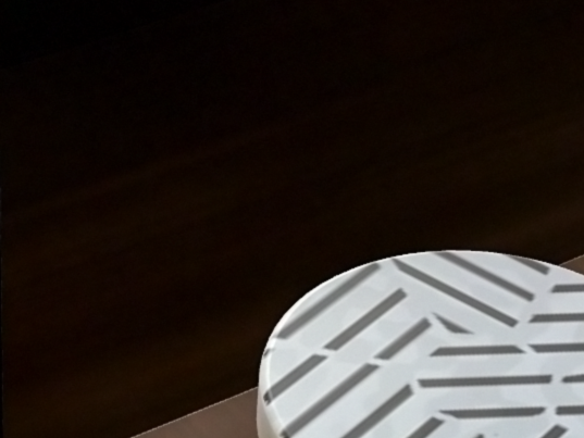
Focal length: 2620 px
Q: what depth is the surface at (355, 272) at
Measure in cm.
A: 64.1 centimeters
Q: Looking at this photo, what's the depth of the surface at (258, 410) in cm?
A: 61.0 centimeters
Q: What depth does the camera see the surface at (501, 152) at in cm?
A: 107.6 centimeters
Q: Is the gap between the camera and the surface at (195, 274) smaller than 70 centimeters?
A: No
